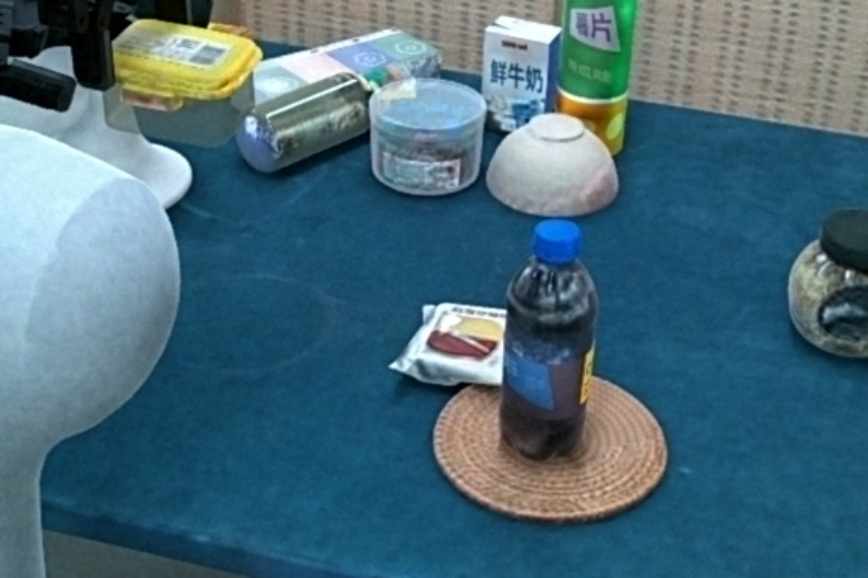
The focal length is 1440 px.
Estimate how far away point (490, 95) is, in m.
1.357
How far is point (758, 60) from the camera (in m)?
1.654
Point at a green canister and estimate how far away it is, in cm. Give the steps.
Location: (602, 85)
Opposite edges: (559, 54), (631, 59)
Size in pixels = sqrt((631 - 559)^2 + (59 - 54)^2) = 72 px
True size ≈ 6.6 cm
Depth = focal length * true size / size in pixels = 1440 * 6.6 / 72 = 132.0 cm
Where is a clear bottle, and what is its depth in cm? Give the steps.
Location: (305, 125)
Opposite edges: (293, 90), (319, 150)
Size in pixels = sqrt((319 - 293)^2 + (150 - 90)^2) = 65 px
True size ≈ 5.8 cm
Depth = focal length * true size / size in pixels = 1440 * 5.8 / 65 = 128.5 cm
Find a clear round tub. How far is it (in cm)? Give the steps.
Location: (446, 166)
Opposite edges: (372, 156), (480, 160)
Size in pixels = sqrt((480 - 372)^2 + (160 - 156)^2) = 108 px
True size ≈ 9.6 cm
Depth = focal length * true size / size in pixels = 1440 * 9.6 / 108 = 128.0 cm
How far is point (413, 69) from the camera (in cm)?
143.3
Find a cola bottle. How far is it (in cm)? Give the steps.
Location: (546, 383)
Opposite edges: (503, 356), (592, 362)
Size in pixels = sqrt((592 - 503)^2 + (362 - 356)^2) = 89 px
True size ≈ 5.7 cm
Depth = focal length * true size / size in pixels = 1440 * 5.7 / 89 = 92.2 cm
